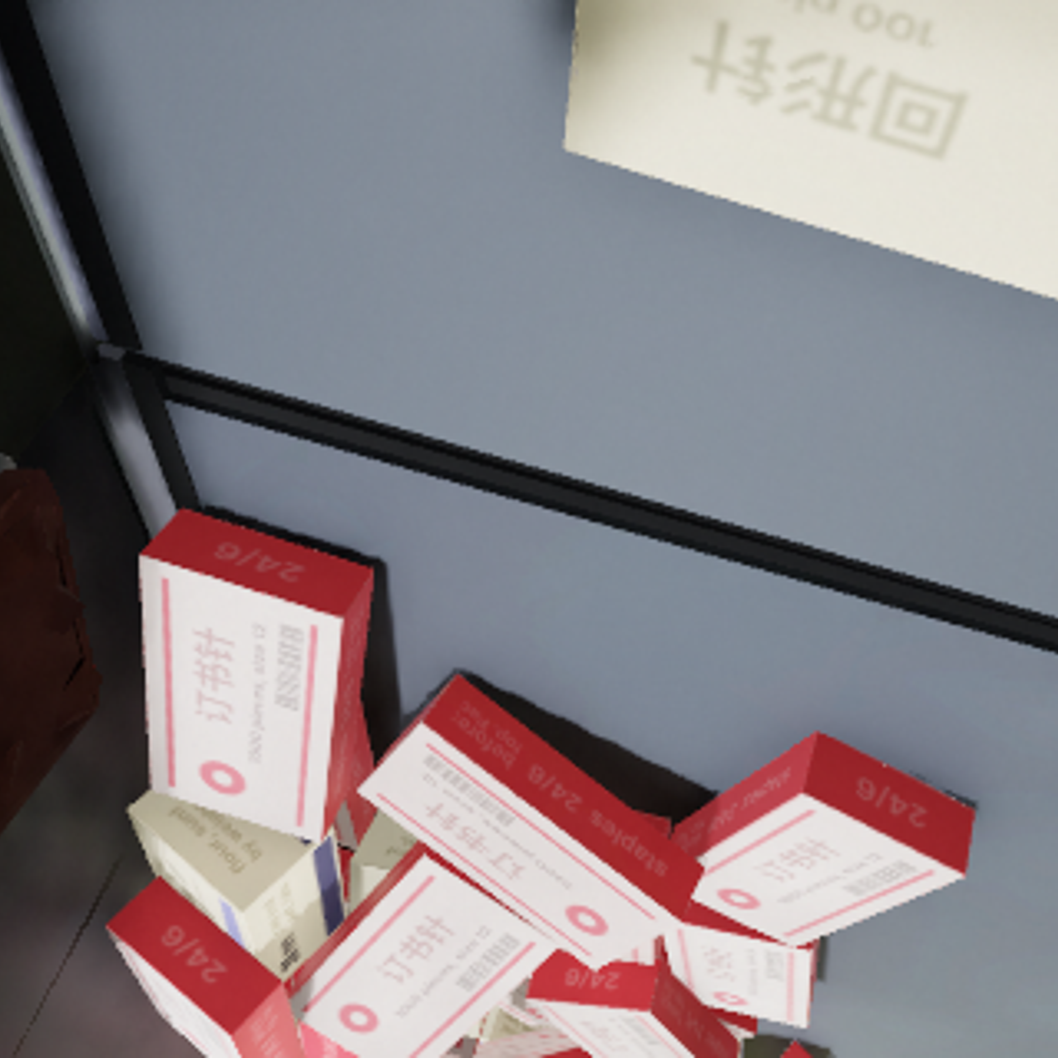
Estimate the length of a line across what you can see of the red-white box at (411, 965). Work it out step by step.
Physical span ≈ 4.0 cm
Edge pixels: (352, 912), (475, 1024)
Span in pixels = √((475 − 352)² + (1024 − 912)²) = 166 px
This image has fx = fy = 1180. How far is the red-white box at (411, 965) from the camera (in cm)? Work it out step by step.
Depth = focal length × physical span / span in pixels = 1180 × 4.0 / 166 = 28.4 cm
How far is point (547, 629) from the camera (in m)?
0.226
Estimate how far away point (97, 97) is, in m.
0.149
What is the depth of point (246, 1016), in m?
0.252
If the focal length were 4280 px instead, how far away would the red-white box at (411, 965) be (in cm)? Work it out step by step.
Depth = focal length × physical span / span in pixels = 4280 × 4.0 / 166 = 103.1 cm
